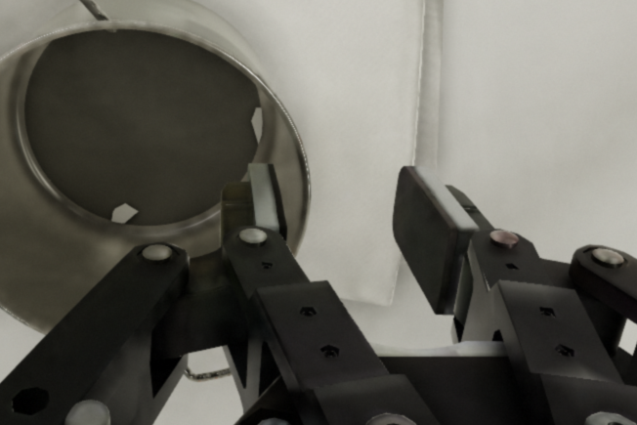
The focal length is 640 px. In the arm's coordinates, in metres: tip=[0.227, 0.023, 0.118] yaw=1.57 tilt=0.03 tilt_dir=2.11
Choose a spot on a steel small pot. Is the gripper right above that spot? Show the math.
Steel small pot: pixel (52, 133)
Where the gripper would land: (301, 129)
Error right in the picture ≈ -0.085 m
Error up in the picture ≈ -0.004 m
Picture right, in the arm's axes = (cos(yaw), sin(yaw)) = (cos(1.57), sin(1.57)) = (0.001, 1.000)
Picture up, in the arm's axes = (-sin(yaw), cos(yaw)) = (-1.000, 0.001)
Move = error right · picture right + error up · picture up = -0.085 · (0.001, 1.000) + (-0.004) · (-1.000, 0.001) = (0.004, -0.085) m
New position = tip + move = (0.227, 0.023) + (0.004, -0.085) = (0.231, -0.062) m
Distance to move = √(0.004² + (-0.085)²) = 0.085 m
Lined up (within 0.02 m)? 0.085 ≥ 0.02, so no
